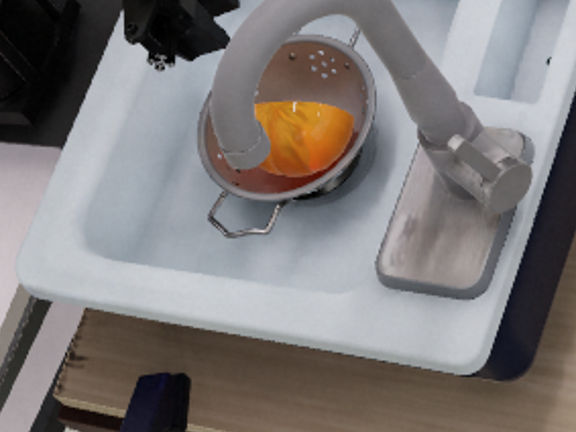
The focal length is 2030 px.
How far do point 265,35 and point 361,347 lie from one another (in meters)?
0.19

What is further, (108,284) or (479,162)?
(108,284)

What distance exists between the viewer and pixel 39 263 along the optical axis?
104.1 centimetres

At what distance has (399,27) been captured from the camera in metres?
0.85

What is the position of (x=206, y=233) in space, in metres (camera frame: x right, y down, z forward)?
(-0.043, 0.009, 1.085)

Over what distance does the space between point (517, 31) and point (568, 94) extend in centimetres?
6.9

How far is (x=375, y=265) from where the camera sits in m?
0.95

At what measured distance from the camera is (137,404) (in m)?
1.05

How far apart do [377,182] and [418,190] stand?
0.329 feet

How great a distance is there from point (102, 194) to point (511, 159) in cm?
25.3

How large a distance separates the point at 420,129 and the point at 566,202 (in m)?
0.11

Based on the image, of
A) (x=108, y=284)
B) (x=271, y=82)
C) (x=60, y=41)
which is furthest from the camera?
(x=60, y=41)

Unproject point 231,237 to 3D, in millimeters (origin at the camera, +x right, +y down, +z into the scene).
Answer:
(-29, 11, 1028)

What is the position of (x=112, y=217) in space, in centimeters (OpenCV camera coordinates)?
(-9.2, 0.1, 107.0)

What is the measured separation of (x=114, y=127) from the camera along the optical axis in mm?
1068

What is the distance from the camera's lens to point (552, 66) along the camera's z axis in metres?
0.97

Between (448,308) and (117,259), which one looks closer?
(448,308)

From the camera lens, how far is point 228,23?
1137mm

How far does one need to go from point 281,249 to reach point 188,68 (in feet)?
0.40

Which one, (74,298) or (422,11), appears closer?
(74,298)

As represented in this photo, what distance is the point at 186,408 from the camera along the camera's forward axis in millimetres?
1059

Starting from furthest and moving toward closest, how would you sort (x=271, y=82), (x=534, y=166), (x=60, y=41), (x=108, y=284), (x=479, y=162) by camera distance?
(x=60, y=41) > (x=271, y=82) > (x=108, y=284) > (x=534, y=166) > (x=479, y=162)

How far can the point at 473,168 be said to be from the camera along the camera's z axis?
0.89m
